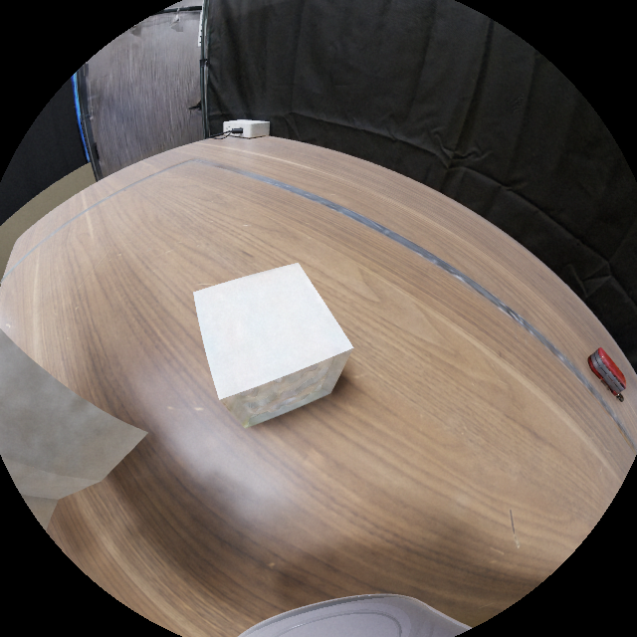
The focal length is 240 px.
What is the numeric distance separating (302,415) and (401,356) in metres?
0.076

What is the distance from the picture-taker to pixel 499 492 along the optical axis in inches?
3.74

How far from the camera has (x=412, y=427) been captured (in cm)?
12.4

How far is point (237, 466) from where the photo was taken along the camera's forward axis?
0.331ft

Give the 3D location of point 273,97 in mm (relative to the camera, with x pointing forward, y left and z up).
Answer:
(431, 120, 587)

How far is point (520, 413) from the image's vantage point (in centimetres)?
13.1

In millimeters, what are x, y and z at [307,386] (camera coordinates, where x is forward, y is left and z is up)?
(105, 5, -31)

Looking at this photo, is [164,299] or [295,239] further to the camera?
[295,239]

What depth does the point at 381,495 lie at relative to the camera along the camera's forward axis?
3.89 inches

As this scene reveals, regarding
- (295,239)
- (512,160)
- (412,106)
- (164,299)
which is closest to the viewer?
(164,299)

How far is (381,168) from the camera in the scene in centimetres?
41.6

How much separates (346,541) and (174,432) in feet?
0.355

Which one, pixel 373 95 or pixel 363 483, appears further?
pixel 373 95

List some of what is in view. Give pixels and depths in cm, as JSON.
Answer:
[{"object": "white power strip", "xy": [258, 128], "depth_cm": 49.1}, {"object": "white cube", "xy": [268, 318], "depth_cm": 9.3}]

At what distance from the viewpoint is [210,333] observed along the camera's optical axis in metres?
0.085

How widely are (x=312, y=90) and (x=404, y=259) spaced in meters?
0.501

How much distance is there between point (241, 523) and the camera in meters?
0.083

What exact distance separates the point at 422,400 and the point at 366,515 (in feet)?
0.252
